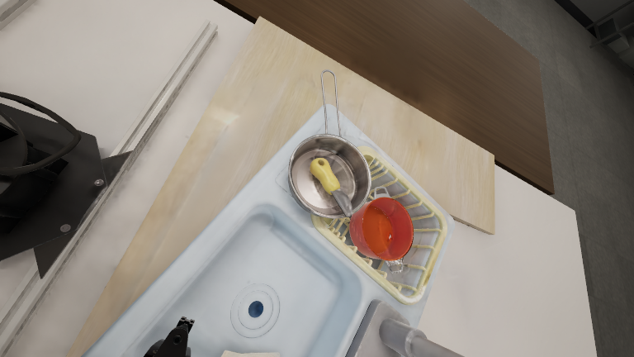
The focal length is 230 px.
Which of the red container at (390, 243) and the yellow handled knife at (327, 175) is the camera farther from?
The farther one is the red container.
What's the z-distance of the metal pot at (348, 167) from the camera?
The camera is 30 cm from the metal pot at (348, 167).
which one closer to camera, the yellow drying rack at (371, 273) or the spot at pixel (397, 173)?
That would be the yellow drying rack at (371, 273).
Estimate the extra distance from the camera to the spot at pixel (409, 217) compared with the spot at pixel (328, 173).
7 cm.
how far the yellow handled knife at (327, 175) from the red container at (390, 243)
Best guess: 18 cm.
